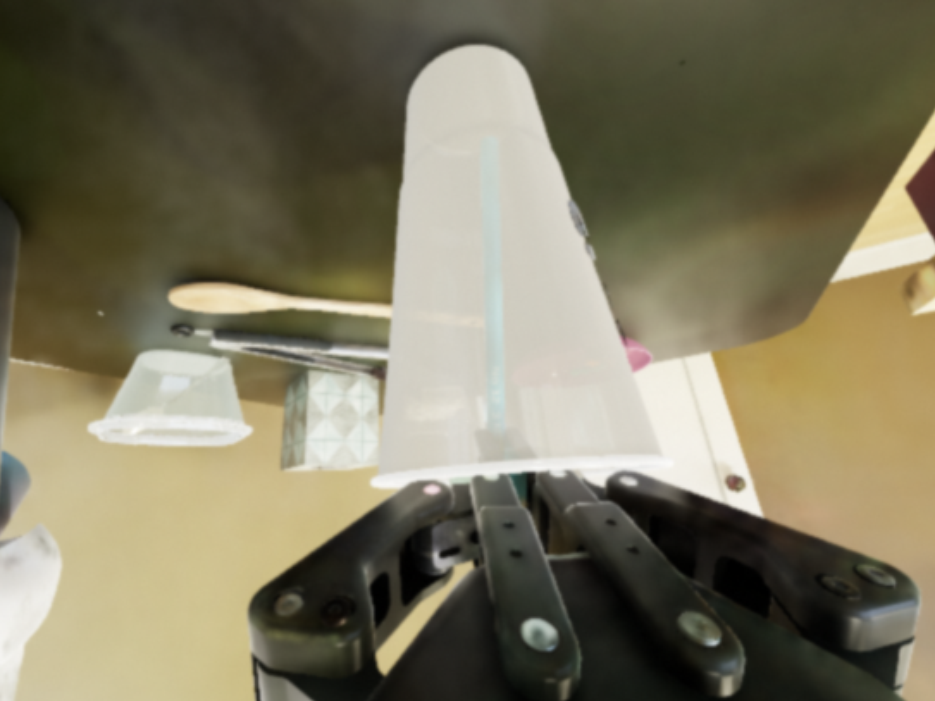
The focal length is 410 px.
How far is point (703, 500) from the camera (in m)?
0.106
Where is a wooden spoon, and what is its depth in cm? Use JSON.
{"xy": [188, 297], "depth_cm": 34.7}
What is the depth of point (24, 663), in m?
0.450
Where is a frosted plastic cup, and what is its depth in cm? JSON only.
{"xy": [515, 260], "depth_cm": 12.4}
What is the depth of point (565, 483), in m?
0.116
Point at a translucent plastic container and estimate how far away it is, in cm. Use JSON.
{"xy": [173, 381], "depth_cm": 46.0}
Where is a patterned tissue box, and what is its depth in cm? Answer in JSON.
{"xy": [329, 440], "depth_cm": 56.6}
